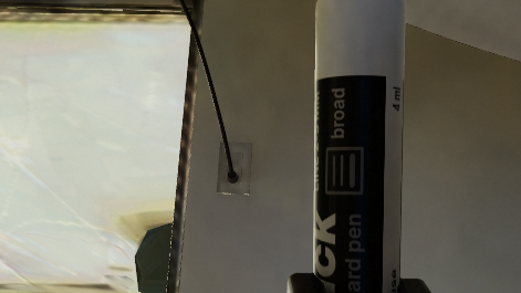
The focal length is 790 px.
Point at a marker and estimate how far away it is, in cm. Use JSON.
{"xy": [358, 92], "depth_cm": 15.6}
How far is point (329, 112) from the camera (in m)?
0.160
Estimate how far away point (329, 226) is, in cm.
15.8
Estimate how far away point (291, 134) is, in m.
1.717
